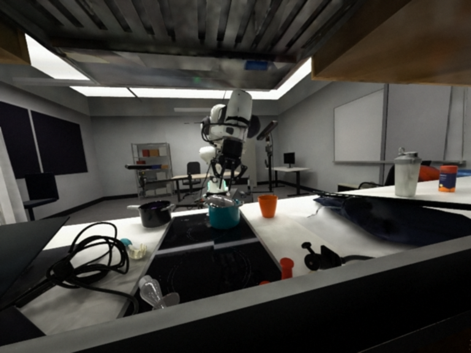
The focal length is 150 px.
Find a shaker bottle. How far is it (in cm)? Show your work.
Location: (404, 180)
Edge pixels: (401, 196), (409, 152)
Size in pixels = √((409 - 401)² + (196 - 152)²) = 45 px
Physical size ≈ 22.2 cm
Depth = focal length · physical size / size in pixels = 150 · 22.2 / 45 = 74.0 cm
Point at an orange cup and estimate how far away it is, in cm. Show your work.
Location: (267, 211)
Edge pixels: (268, 194), (268, 218)
Size in pixels = 218 - 194 = 24 px
Physical size ≈ 10.1 cm
Depth = focal length · physical size / size in pixels = 150 · 10.1 / 24 = 63.1 cm
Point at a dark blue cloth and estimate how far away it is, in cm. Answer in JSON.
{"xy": [392, 225], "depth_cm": 38.5}
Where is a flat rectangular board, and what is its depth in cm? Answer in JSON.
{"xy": [459, 207], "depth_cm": 40.2}
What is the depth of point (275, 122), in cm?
86.1
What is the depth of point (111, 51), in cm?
46.1
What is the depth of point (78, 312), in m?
0.254
